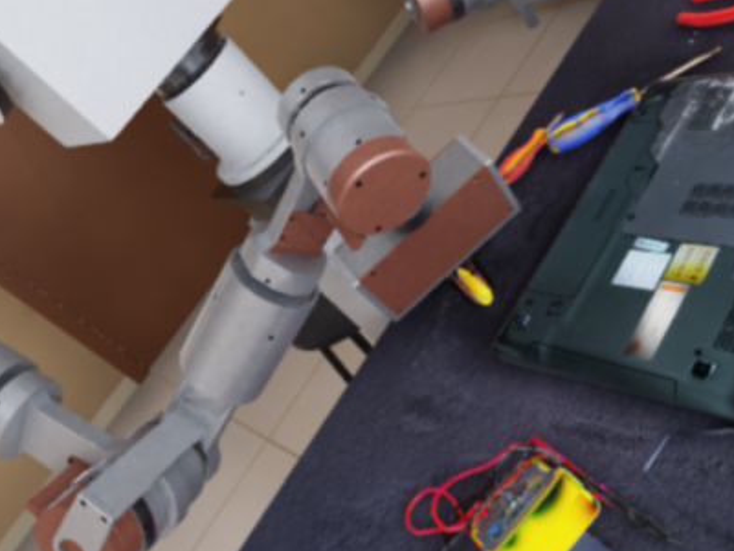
Is the surface at (487, 120) at a shallower depth than the multimeter at (551, 522)? Format: JSON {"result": false}
How far back from the lens is the laptop at (681, 309), in cm? Format: JSON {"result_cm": 59.7}
What's the depth to the surface at (296, 375), in cm? Format: JSON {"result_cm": 233.1}
What depth does the camera see the surface at (290, 217) at, in cm? Format: JSON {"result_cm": 52.4}
which of the surface at (661, 337) and the surface at (320, 373) does the camera see from farther away
Format: JSON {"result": "surface at (320, 373)"}
What's the depth of the surface at (679, 471) in this frame, in cm? Format: JSON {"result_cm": 54.2}
